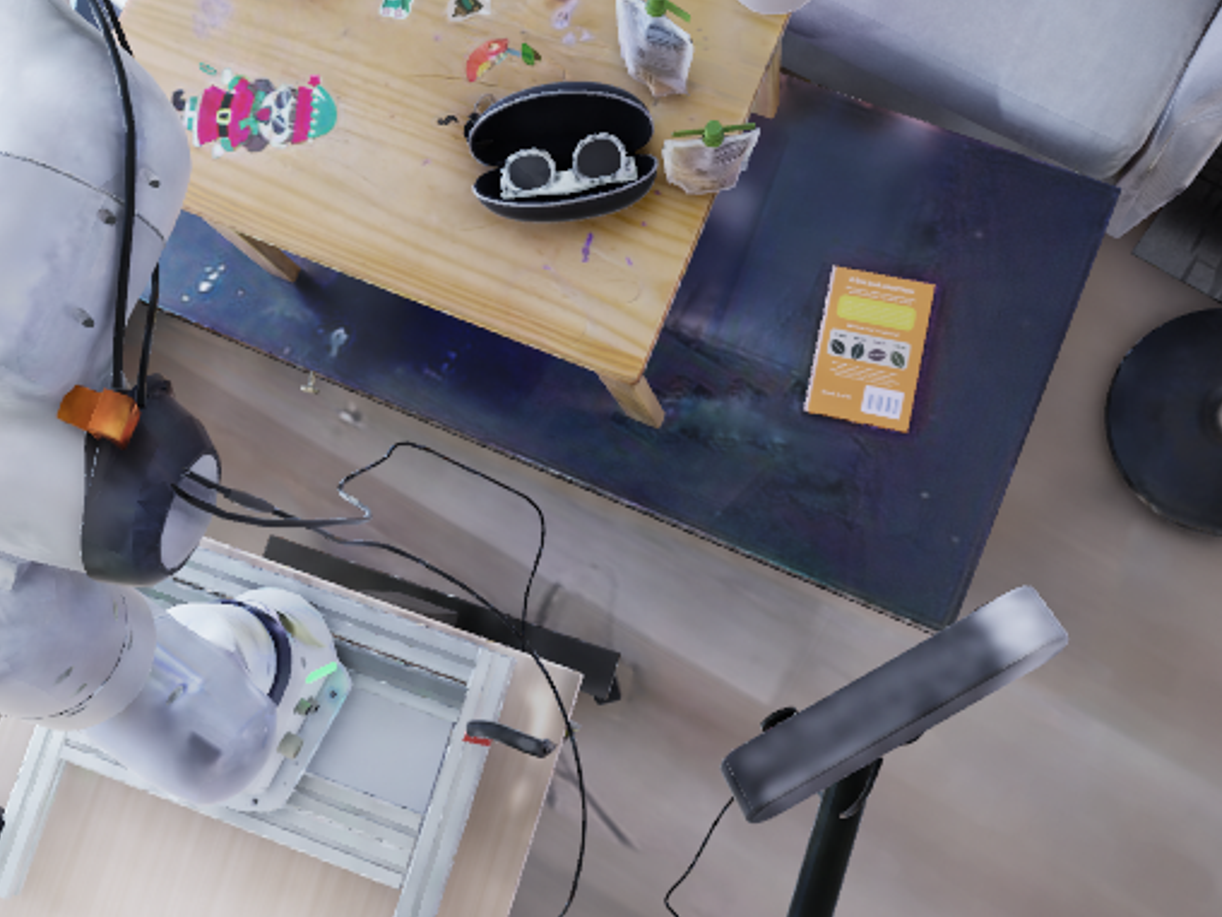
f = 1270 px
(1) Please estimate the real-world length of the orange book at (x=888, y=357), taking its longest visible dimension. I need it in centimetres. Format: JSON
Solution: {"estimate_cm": 19.2}
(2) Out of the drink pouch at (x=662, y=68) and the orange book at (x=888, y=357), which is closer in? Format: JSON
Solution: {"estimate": "drink pouch"}
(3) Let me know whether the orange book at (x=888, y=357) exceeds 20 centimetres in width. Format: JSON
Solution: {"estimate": false}
